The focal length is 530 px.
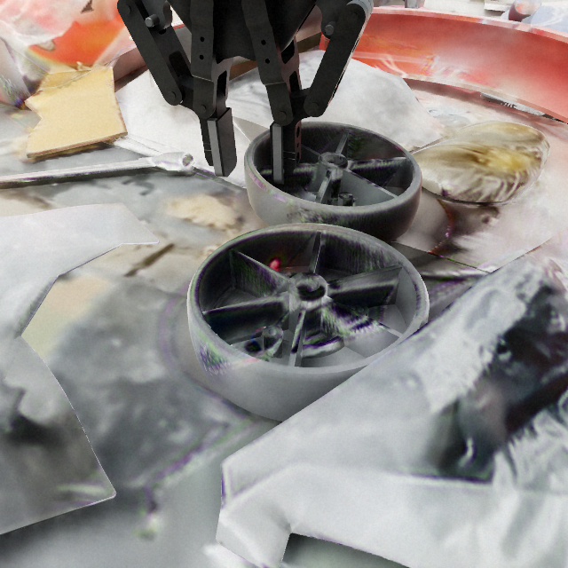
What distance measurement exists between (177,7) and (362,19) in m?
0.096

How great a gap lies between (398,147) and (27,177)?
0.264 m

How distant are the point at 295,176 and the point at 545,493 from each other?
213mm

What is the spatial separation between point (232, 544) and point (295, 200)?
177 mm

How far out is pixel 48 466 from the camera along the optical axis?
17.8cm

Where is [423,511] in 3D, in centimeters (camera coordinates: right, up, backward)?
(4.3, -7.0, -16.2)

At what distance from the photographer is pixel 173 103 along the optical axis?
11.95 inches

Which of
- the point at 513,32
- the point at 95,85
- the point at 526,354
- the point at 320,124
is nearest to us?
the point at 526,354

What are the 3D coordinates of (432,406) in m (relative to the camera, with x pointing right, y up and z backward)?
(0.051, -0.042, -0.180)

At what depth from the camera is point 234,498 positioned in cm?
17.5

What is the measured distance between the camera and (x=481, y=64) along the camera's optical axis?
1.513 feet

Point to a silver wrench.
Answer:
(177, 158)

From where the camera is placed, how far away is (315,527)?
167 millimetres

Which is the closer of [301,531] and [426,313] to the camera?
[301,531]

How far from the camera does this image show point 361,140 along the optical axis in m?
0.359

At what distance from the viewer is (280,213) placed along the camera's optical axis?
294mm

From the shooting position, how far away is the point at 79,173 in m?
0.387

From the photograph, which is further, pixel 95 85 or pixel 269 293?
pixel 95 85
